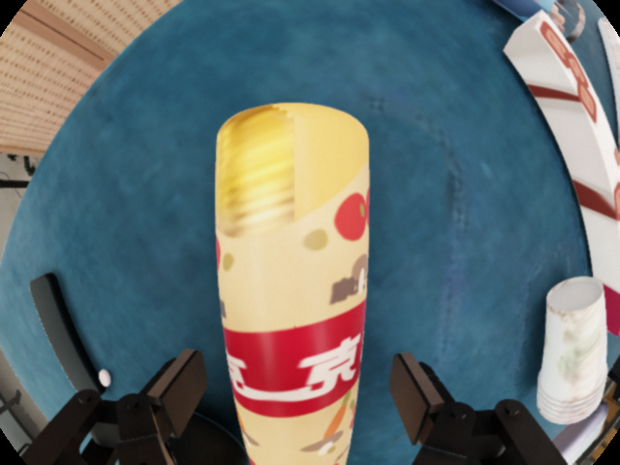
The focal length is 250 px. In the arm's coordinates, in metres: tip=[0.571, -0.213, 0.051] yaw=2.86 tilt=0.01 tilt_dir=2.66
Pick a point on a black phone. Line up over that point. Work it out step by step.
Black phone: pixel (69, 346)
Where the gripper would land: (298, 335)
Gap right in the image ≈ -0.194 m
Gap up in the image ≈ -0.035 m
Image right, in the arm's axes = (cos(yaw), sin(yaw)) = (cos(2.86), sin(2.86)) = (-0.961, 0.278)
Image up, in the arm's axes = (-sin(yaw), cos(yaw)) = (-0.278, -0.961)
Move = gap right × image right + gap up × image up = -0.194 × (-0.961, 0.278) + (-0.035) × (-0.278, -0.961) = (0.196, -0.020) m
New position = tip + move = (0.571, -0.213) + (0.196, -0.020) = (0.767, -0.233) m
Length of the move = √(0.196² + (-0.020)²) = 0.197 m
Lined up before the move (within 0.02 m)? 0.197 ≥ 0.02, so no
